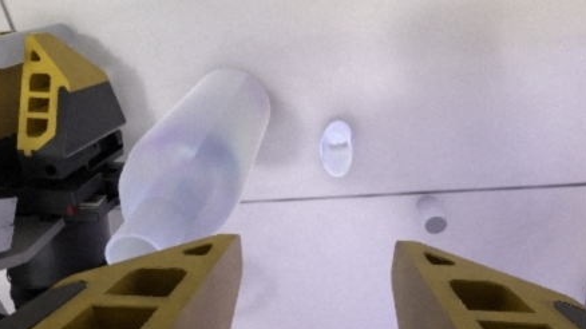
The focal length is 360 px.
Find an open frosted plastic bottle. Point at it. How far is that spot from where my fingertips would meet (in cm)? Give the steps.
Where the fingertips would meet: pixel (317, 256), depth ≈ 9.4 cm
Open frosted plastic bottle: pixel (157, 190), depth ≈ 13.2 cm
Forward = object depth − fingertip depth = 13.2 − 9.4 = 3.8 cm
Right of the fingertips ≈ -5.9 cm
Down from the fingertips ≈ -0.9 cm
Total distance = √(forward² + right² + down²) = √(3.8² + (-5.9)² + (-0.9)²) = 7.1 cm
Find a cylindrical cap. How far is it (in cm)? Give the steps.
Position in the image: (434, 214)
Opposite edges: (423, 196), (438, 232)
Span in the image = √((438 − 423)² + (232 − 196)²) = 39 px
Physical span ≈ 2.6 cm
Distance from the camera = focal length × physical span ÷ span in the image = 360 × 2.6 ÷ 39 = 24.0 cm
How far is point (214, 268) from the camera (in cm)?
7.2
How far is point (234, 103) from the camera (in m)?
0.19
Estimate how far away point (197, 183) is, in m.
0.14
